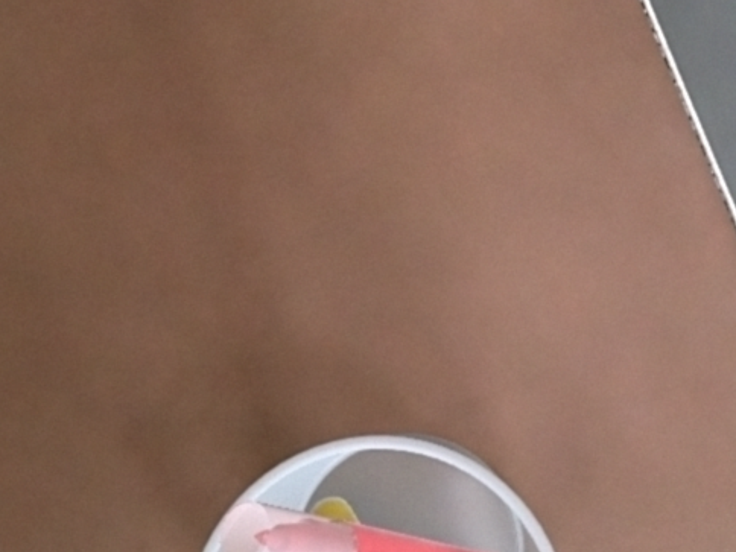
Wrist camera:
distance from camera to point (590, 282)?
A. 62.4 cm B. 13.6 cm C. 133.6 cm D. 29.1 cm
D
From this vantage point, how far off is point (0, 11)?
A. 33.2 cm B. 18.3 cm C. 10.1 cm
A
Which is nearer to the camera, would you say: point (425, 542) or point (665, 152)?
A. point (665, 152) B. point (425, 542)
B
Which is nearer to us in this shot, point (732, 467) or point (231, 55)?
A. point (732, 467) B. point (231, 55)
A
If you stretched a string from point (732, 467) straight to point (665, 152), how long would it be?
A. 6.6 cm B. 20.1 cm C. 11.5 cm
C
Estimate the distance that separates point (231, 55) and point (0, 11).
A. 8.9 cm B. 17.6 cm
A
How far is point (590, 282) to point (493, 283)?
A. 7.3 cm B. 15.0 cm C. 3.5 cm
C
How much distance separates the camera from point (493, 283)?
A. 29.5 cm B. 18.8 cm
A
